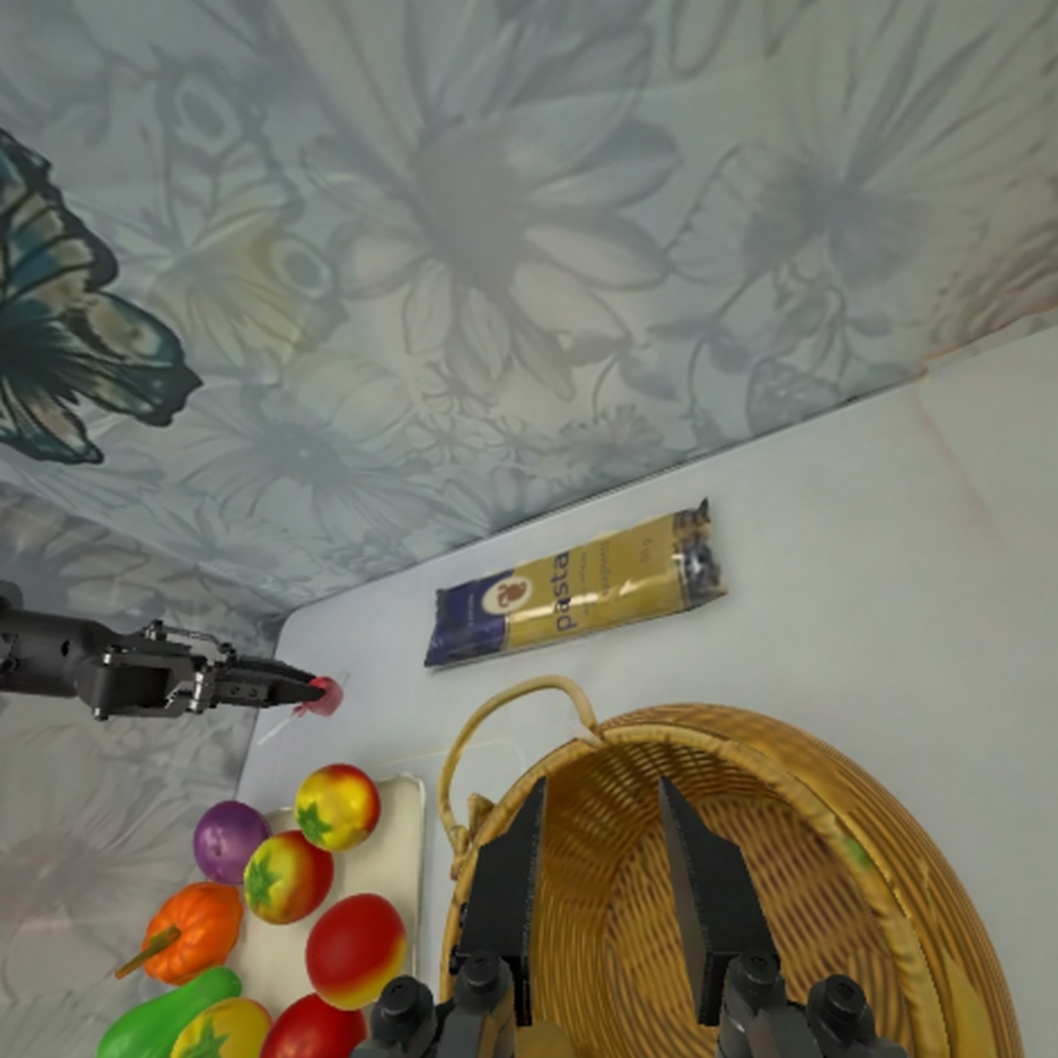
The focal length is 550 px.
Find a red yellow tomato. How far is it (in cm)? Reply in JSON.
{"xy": [341, 953], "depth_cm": 37.3}
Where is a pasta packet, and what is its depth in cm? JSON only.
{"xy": [578, 580], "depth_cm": 45.6}
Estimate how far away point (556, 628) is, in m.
0.454
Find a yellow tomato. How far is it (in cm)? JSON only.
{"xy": [321, 808], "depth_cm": 44.7}
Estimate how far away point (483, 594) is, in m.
0.511
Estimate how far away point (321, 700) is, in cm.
38.3
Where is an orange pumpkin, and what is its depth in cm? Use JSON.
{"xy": [174, 957], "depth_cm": 48.4}
